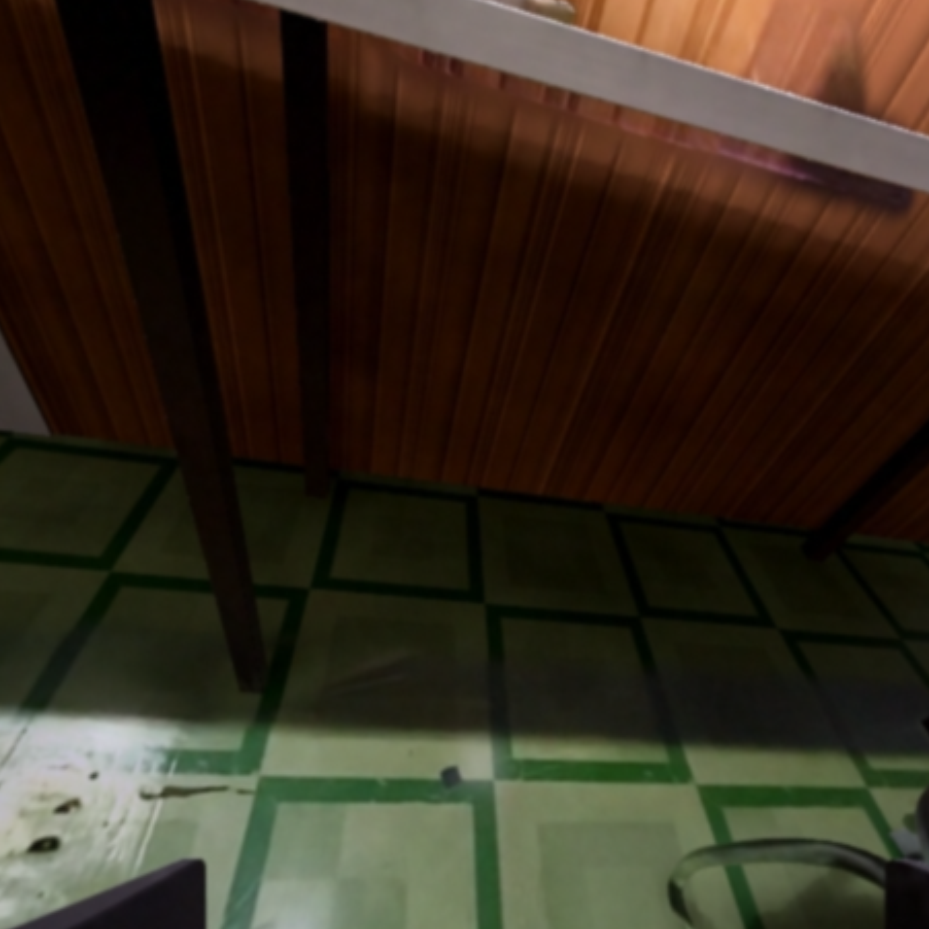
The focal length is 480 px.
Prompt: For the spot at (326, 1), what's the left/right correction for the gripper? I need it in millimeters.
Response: Left by 65 millimeters.

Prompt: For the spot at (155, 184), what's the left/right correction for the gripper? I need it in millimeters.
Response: Left by 182 millimeters.

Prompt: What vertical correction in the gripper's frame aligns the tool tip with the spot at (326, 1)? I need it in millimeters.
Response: Up by 244 millimeters.

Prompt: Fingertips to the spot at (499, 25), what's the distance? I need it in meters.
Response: 0.269 meters.

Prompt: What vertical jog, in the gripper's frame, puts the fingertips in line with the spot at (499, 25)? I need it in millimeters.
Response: Up by 241 millimeters.

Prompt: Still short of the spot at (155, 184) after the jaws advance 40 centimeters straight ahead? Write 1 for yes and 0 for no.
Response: 0

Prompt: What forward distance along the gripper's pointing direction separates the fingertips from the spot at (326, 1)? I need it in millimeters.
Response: 115 millimeters.

